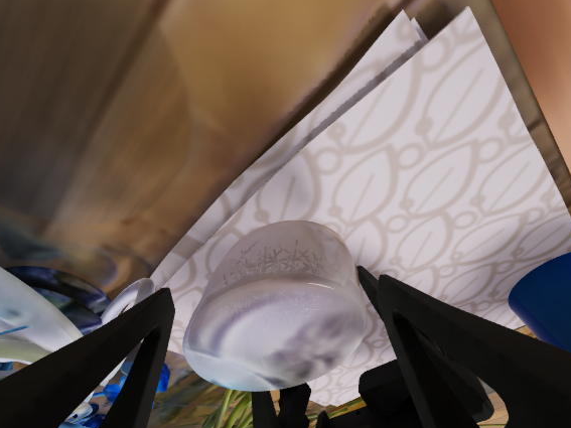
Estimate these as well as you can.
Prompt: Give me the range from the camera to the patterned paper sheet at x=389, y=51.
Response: 10.7 cm

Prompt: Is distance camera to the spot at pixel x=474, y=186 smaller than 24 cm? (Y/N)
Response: Y

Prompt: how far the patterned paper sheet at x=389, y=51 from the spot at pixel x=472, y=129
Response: 5.7 cm

